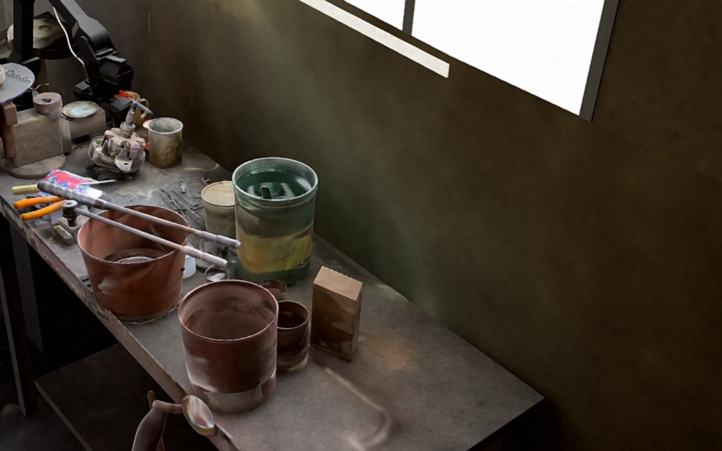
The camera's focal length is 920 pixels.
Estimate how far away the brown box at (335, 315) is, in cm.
182.9
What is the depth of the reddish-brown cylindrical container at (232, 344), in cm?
161.5
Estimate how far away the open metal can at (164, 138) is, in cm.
236.3
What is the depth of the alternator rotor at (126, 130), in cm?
218.3
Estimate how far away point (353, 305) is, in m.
1.691
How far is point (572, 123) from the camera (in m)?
1.498
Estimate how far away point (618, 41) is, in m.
1.383
